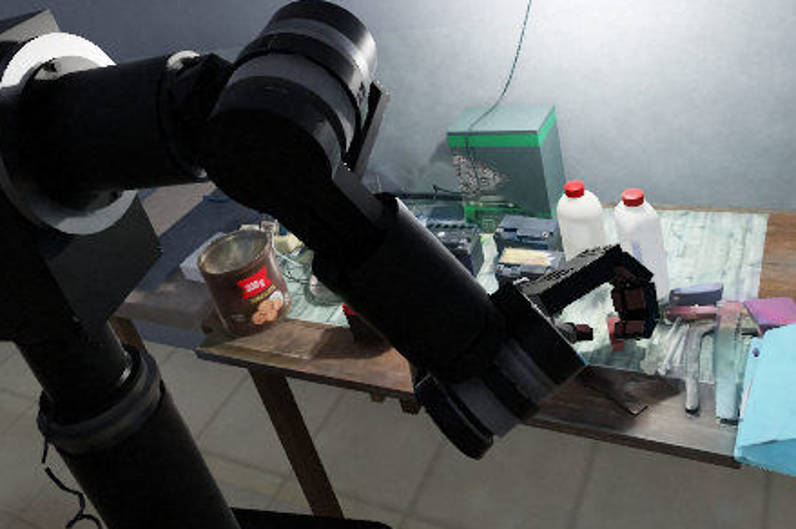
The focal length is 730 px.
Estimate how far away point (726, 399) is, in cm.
105.3
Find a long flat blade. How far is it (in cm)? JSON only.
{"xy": [726, 408], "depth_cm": 104.0}
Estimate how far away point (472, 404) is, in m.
0.740
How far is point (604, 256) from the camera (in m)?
1.105
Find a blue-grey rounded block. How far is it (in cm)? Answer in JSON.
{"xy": [706, 298], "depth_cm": 122.5}
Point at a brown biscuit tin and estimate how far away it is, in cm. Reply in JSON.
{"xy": [263, 287], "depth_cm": 147.1}
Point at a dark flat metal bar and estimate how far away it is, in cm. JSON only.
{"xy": [624, 395], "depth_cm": 111.2}
